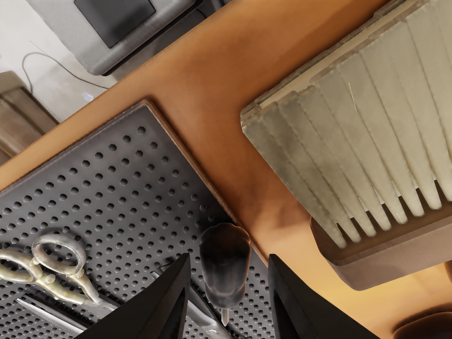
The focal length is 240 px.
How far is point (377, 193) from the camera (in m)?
0.084
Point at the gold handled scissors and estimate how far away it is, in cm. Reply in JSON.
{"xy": [102, 309], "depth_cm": 15.5}
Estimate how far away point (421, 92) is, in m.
0.064
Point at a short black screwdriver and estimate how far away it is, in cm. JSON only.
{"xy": [222, 247], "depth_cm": 10.5}
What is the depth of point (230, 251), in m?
0.104
